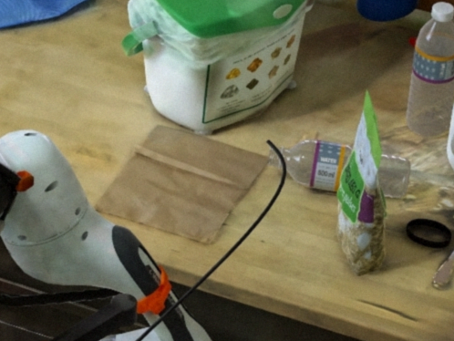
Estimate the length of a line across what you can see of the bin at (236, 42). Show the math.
True size: about 24.8 cm
Edges: (131, 27), (302, 27)
Apparent size = 302 - 131 = 171 px
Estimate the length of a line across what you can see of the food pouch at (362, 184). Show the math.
True size: about 22.2 cm
Edges: (360, 276), (364, 103)
Apparent size = sqrt((364 - 360)^2 + (276 - 103)^2) = 173 px
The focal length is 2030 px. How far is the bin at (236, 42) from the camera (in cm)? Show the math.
Depth = focal length * true size / apparent size = 2030 * 24.8 / 171 = 294.4 cm
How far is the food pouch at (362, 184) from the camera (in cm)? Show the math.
Depth = focal length * true size / apparent size = 2030 * 22.2 / 173 = 260.5 cm
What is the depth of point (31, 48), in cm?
295.8
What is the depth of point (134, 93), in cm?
288.6
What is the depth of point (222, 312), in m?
2.651
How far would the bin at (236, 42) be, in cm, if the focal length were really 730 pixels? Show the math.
Depth = focal length * true size / apparent size = 730 * 24.8 / 171 = 105.9 cm
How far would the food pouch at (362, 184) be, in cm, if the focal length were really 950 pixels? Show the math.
Depth = focal length * true size / apparent size = 950 * 22.2 / 173 = 121.9 cm
